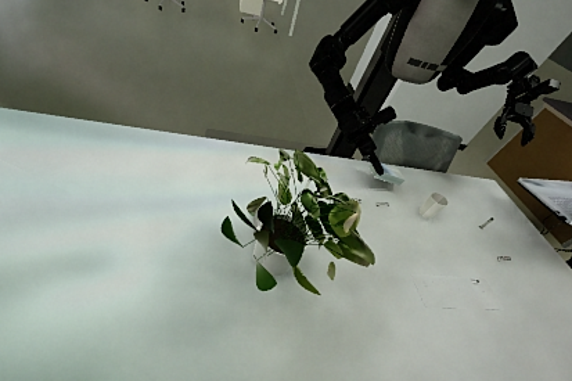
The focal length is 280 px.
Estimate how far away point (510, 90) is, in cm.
117.9
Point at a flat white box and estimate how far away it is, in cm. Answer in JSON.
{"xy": [389, 175], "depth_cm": 109.0}
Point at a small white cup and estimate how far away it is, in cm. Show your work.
Position in the image: (436, 200)
Endpoints: (423, 216), (443, 196)
Size in pixels = √((443 − 423)² + (216 − 196)²) = 28 px
Real size ≈ 10.2 cm
Distance = focal length × real size ÷ size in pixels = 280 × 10.2 ÷ 28 = 102.0 cm
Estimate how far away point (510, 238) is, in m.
1.12
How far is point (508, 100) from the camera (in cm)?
119.1
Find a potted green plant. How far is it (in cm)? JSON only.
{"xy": [276, 259], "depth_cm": 70.3}
